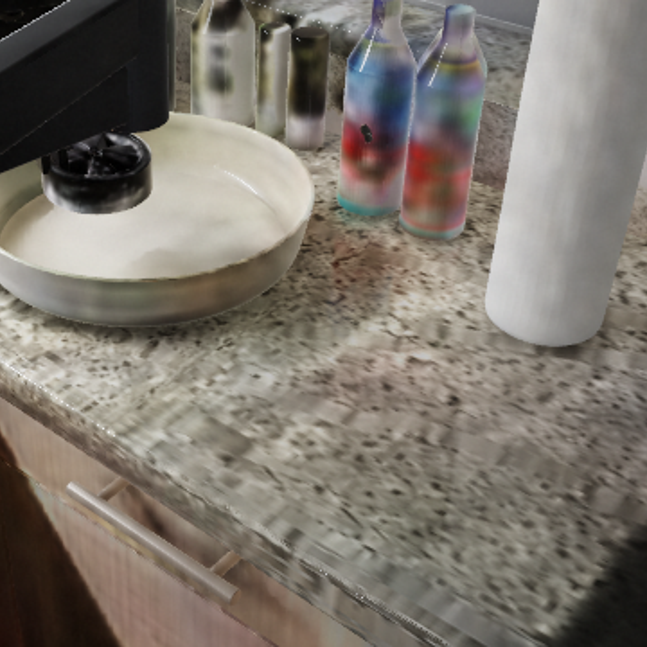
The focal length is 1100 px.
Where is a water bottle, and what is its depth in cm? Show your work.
Location: (453, 74)
Opposite edges: (411, 118), (479, 126)
Span in the image = √((479 - 411)² + (126 - 118)²) = 68 px
True span ≈ 5.4 cm
Distance from the camera = focal length · true span / span in the image = 1100 · 5.4 / 68 = 87.4 cm
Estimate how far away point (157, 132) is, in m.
1.031
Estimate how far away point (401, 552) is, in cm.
65.6
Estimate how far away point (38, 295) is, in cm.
83.3
